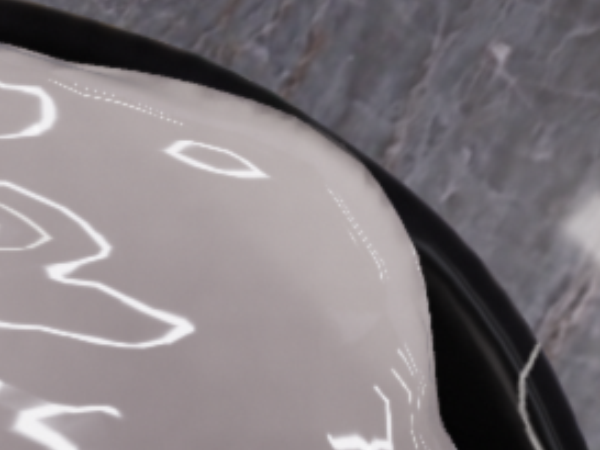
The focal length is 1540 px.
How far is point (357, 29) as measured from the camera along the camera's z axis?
413 millimetres

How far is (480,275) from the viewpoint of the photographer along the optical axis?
0.089 meters

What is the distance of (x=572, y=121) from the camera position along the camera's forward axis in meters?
0.409

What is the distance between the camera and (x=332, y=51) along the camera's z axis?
41.2 cm

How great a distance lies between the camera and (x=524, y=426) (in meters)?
0.087

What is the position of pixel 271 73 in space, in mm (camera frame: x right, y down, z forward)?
(-8, -41, 412)

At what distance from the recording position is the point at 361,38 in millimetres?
413

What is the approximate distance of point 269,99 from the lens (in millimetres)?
91

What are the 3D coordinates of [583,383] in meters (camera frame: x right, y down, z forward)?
(0.074, 0.041, 0.399)

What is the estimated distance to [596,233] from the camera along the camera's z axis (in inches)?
15.93

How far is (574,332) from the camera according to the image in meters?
0.401

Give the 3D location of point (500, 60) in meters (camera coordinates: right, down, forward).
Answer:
(0.054, -0.044, 0.412)
